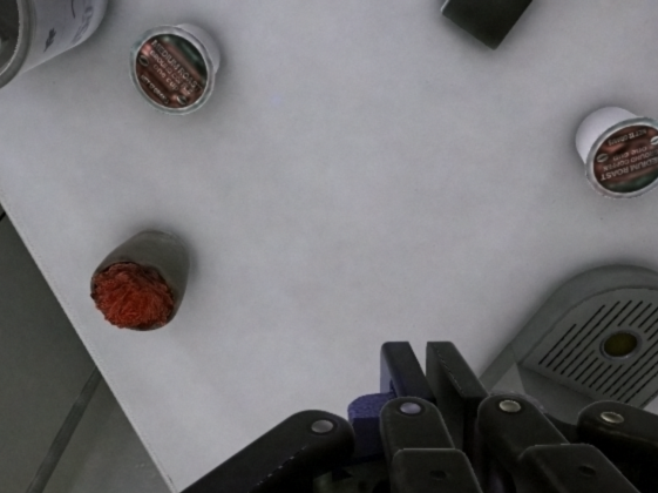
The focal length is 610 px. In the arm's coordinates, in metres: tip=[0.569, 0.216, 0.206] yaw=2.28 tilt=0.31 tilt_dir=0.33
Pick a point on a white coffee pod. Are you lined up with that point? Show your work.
White coffee pod: at (177, 79)
Going straight down, the gripper lands at: (390, 105)
Offset right in the picture ≈ -0.124 m
Offset up in the picture ≈ 0.026 m
Picture right, in the arm's axes = (cos(yaw), sin(yaw)) = (cos(2.28), sin(2.28)) = (-0.651, 0.759)
Picture up, in the arm's axes = (-sin(yaw), cos(yaw)) = (-0.759, -0.651)
Move = offset right * picture right + offset up * picture up = -0.124 * (-0.651, 0.759) + 0.026 * (-0.759, -0.651) = (0.061, -0.111) m
Target = tip + move = (0.569, 0.216) + (0.061, -0.111) = (0.630, 0.105) m
Length of the move = sqrt(0.061^2 + (-0.111)^2) = 0.127 m
Lined up (within 0.02 m)? 0.127 >= 0.02, so no
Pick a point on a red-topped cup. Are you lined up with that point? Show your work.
Red-topped cup: at (143, 289)
Going straight down, the gripper lands at: (390, 105)
Offset right in the picture ≈ -0.159 m
Offset up in the picture ≈ -0.110 m
Picture right, in the arm's axes = (cos(yaw), sin(yaw)) = (cos(2.28), sin(2.28)) = (-0.651, 0.759)
Picture up, in the arm's axes = (-sin(yaw), cos(yaw)) = (-0.759, -0.651)
Move = offset right * picture right + offset up * picture up = -0.159 * (-0.651, 0.759) + (-0.110) * (-0.759, -0.651) = (0.187, -0.049) m
Target = tip + move = (0.569, 0.216) + (0.187, -0.049) = (0.756, 0.167) m
Length of the move = sqrt(0.187^2 + (-0.049)^2) = 0.193 m
Lined up (within 0.02 m)? 0.193 >= 0.02, so no
